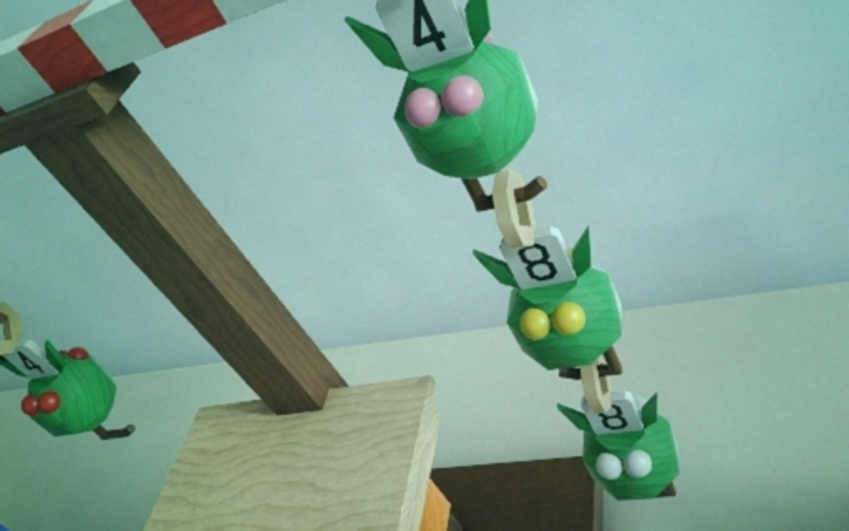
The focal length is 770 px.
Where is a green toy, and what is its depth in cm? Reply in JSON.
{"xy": [629, 432], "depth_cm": 31.1}
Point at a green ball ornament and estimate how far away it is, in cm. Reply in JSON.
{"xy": [72, 392], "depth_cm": 35.7}
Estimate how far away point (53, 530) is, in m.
0.60
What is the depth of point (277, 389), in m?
0.32
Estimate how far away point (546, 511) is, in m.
0.41
